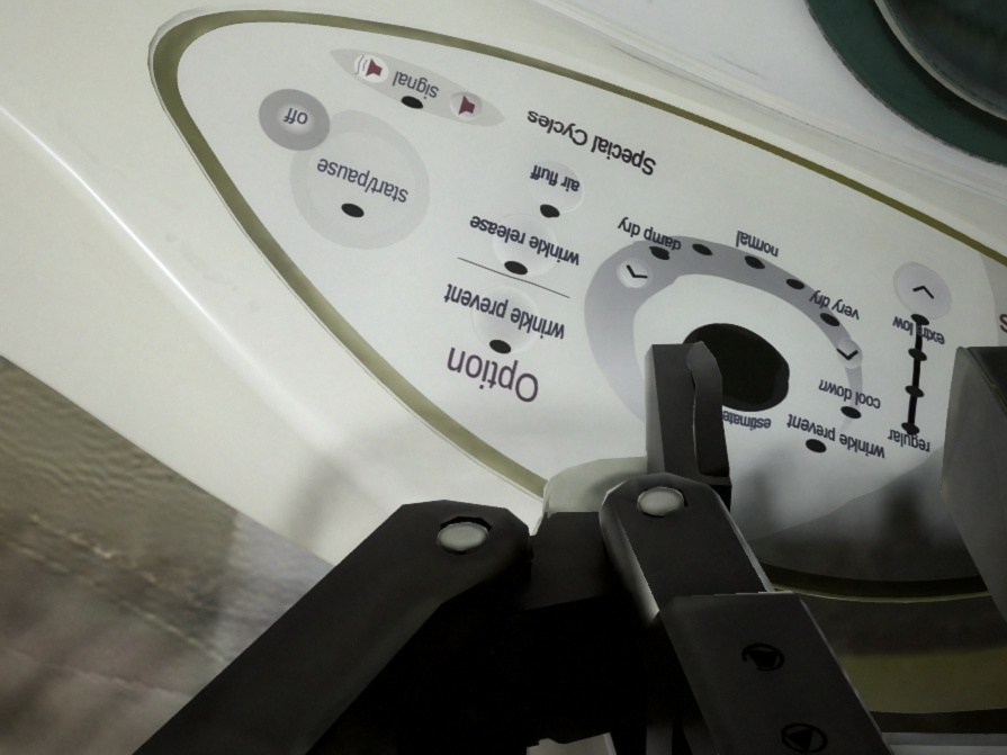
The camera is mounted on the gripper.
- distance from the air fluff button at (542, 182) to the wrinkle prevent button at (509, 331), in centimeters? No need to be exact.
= 5
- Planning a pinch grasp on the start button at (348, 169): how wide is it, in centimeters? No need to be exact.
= 3
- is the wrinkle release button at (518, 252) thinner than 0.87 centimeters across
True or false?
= False
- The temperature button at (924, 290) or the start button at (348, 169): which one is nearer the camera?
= start button
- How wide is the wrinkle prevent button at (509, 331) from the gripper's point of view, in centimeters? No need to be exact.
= 2
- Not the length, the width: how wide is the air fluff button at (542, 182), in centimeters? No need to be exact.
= 2
